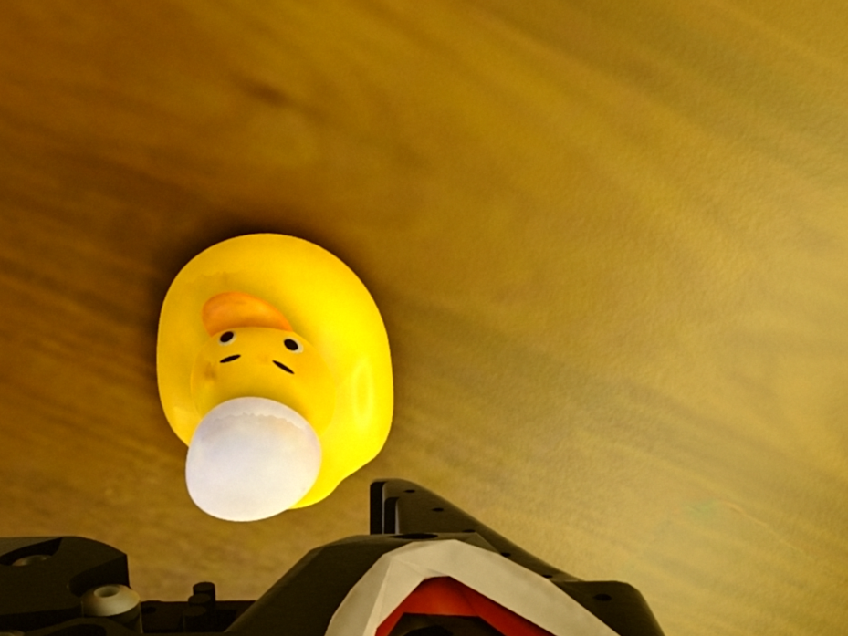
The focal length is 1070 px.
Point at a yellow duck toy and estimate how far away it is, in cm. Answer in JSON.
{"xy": [282, 403], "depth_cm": 18.9}
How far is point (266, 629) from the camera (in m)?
0.077
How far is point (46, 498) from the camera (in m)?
0.253
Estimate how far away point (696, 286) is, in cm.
23.8
